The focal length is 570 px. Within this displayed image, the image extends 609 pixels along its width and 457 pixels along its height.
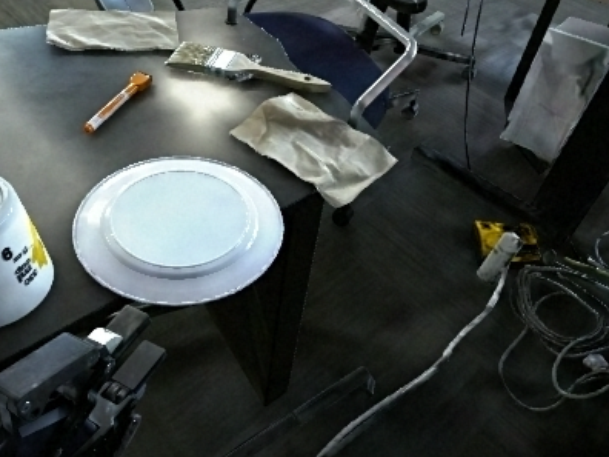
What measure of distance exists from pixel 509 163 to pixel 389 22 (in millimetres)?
1292

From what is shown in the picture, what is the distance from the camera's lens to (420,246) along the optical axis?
1529 millimetres

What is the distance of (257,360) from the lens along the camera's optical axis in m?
1.023

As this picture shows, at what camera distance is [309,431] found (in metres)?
1.134

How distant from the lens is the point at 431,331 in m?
1.340

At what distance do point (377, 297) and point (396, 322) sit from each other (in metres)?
0.079

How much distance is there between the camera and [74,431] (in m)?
0.350

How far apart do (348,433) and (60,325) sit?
826mm

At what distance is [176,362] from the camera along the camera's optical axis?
1205mm

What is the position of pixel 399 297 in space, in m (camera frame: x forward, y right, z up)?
(1.399, 0.234, -0.171)

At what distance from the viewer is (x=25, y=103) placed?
628 mm

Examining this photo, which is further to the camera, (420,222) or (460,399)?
(420,222)

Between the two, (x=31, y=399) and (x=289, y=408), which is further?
(x=289, y=408)

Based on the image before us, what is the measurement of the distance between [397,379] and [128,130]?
85.8 cm

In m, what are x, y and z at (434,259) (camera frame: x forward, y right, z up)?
(1.504, 0.345, -0.082)

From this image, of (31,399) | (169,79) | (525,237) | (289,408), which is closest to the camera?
(31,399)

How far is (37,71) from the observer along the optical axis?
67.3 cm
